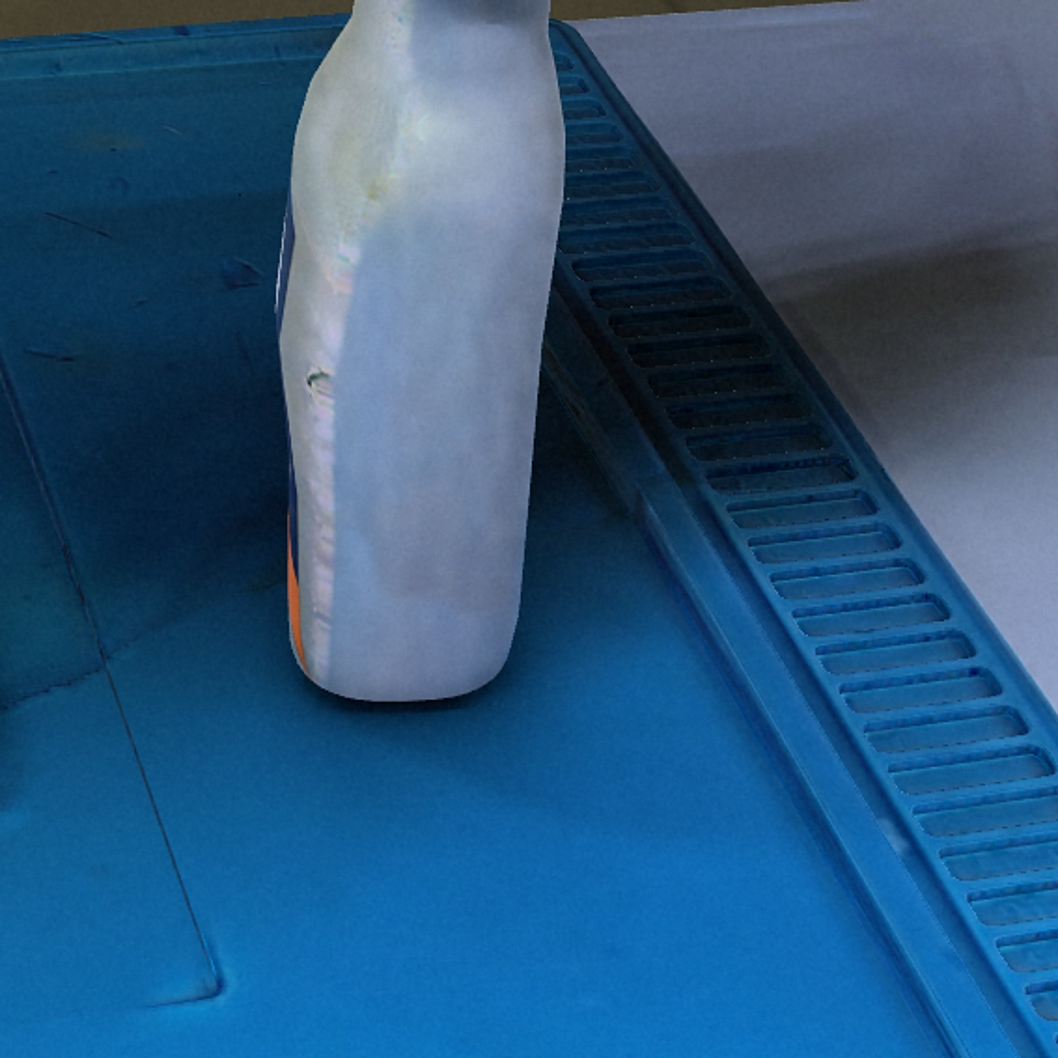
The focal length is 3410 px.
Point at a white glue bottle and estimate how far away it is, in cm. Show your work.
Pixel: (430, 484)
Opposite edges: (276, 331), (540, 359)
Size in pixels = sqrt((540 - 276)^2 + (359 - 331)^2) = 265 px
Real size: about 2.5 cm
Distance = focal length * real size / size in pixels = 3410 * 2.5 / 265 = 32.2 cm
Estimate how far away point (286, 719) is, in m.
0.34
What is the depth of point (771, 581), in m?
0.36
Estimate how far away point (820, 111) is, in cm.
45.5
